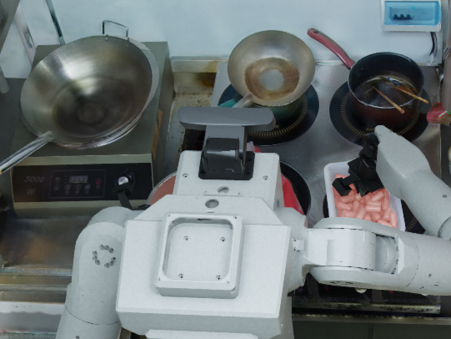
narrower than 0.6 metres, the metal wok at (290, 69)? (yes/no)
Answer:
yes
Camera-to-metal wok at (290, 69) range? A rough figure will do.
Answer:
2.8 metres
